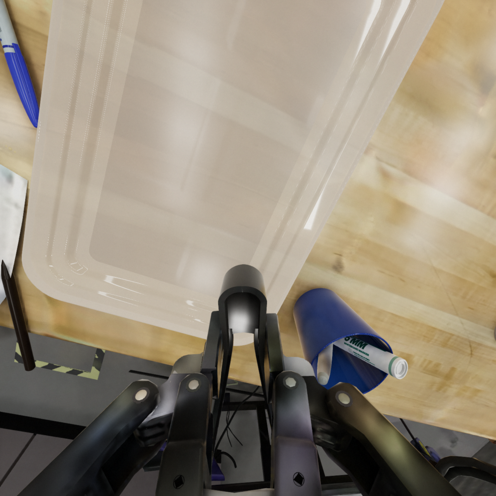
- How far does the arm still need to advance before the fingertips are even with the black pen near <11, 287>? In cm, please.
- 11.4 cm
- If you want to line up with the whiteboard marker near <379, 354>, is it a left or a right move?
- Right
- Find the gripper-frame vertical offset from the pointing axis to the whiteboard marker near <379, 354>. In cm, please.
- Down 8.5 cm
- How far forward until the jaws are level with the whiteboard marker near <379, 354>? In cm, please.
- 5.3 cm
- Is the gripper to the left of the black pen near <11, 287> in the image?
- No
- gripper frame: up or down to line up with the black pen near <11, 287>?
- Down
